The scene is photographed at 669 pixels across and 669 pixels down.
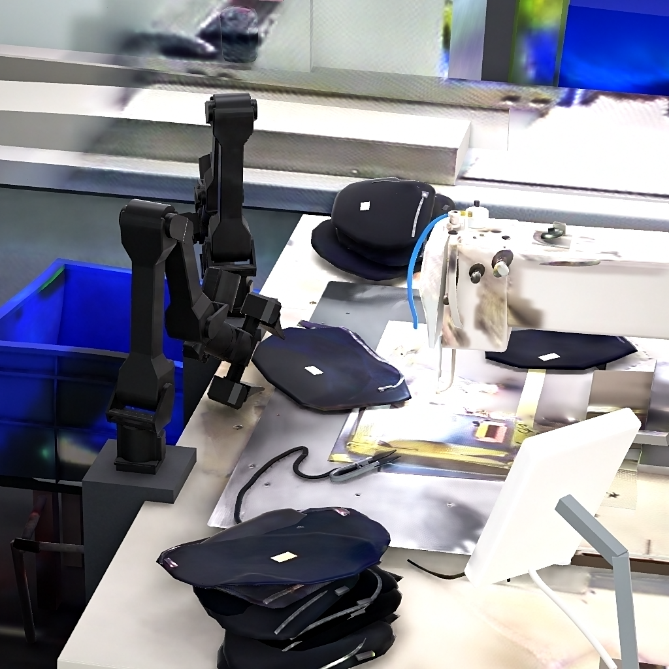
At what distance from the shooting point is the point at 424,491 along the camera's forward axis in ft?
10.325

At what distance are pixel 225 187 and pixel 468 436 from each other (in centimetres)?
65.8

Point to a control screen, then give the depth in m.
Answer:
(563, 473), 2.693 m

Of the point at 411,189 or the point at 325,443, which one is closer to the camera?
the point at 325,443

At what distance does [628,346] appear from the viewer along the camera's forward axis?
359.9 centimetres

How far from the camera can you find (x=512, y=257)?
127.73 inches

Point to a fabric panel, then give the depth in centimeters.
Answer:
[319,373], 348.4 centimeters

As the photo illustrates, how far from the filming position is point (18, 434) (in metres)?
4.101

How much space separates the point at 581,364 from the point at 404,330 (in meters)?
0.326

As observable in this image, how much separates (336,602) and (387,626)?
2.99 inches

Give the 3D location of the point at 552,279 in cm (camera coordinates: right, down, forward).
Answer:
(33.2, -8.3, 324.9)

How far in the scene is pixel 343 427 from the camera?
10.934ft

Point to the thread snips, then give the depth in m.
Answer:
[336,475], 3.174 m

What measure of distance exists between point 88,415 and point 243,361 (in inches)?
29.22

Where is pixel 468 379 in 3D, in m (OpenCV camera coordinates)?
(0.219, 0.075, 3.498)

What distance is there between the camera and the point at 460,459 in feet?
10.618

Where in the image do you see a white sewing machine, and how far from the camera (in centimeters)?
(564, 261), 323.3 centimeters

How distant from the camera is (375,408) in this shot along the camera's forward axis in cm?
339.2

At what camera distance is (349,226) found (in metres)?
3.987

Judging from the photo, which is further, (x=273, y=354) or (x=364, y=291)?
(x=364, y=291)

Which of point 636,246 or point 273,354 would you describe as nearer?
point 636,246

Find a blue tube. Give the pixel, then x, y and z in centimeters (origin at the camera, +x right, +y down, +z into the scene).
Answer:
(415, 319), at (12.7, -2.3, 332.2)
